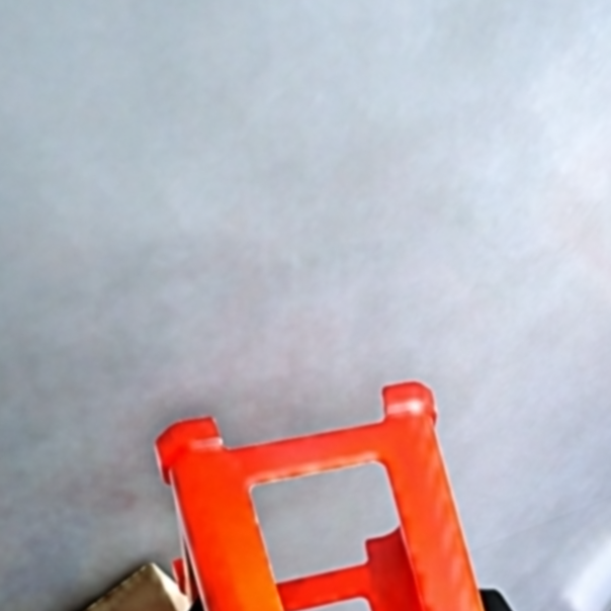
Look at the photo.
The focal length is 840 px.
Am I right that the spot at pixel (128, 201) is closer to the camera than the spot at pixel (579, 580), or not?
yes
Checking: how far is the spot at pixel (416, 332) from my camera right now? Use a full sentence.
The spot at pixel (416, 332) sits 150 mm from the camera.
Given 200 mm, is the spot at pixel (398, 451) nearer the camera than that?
yes
